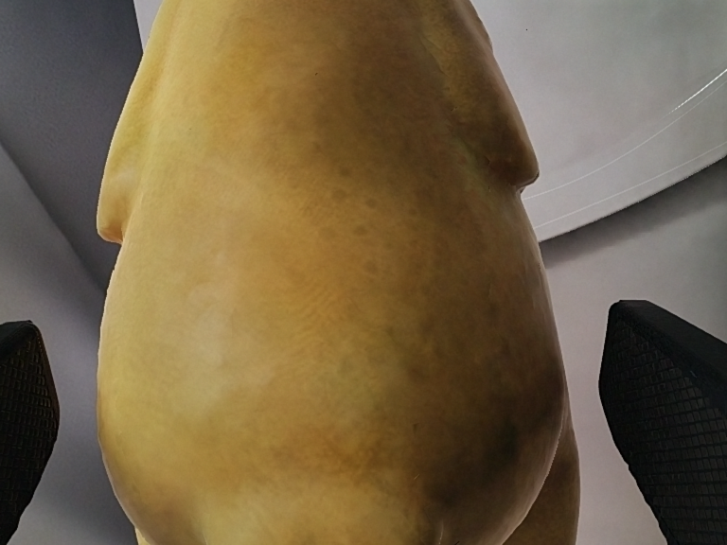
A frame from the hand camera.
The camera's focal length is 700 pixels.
Depth-wise, along the approach, the spot at [363, 33] lies in front of the fingers by 1 centimeter.
Only counting the approach direction, the spot at [550, 271] is forward of the fingertip plane by 19 centimeters.
Getting the TCP in line with the spot at [581, 58] takes 11 centimeters to the right and 2 centimeters up.
The gripper's vertical error to the spot at [363, 33], expressed in its own frame, is 5 centimeters up.
Along the gripper's pointing direction, the spot at [581, 58] lies ahead of the fingertips by 20 centimeters.
Lining my fingers up with the spot at [550, 271] takes a sideways move of 10 centimeters to the right.
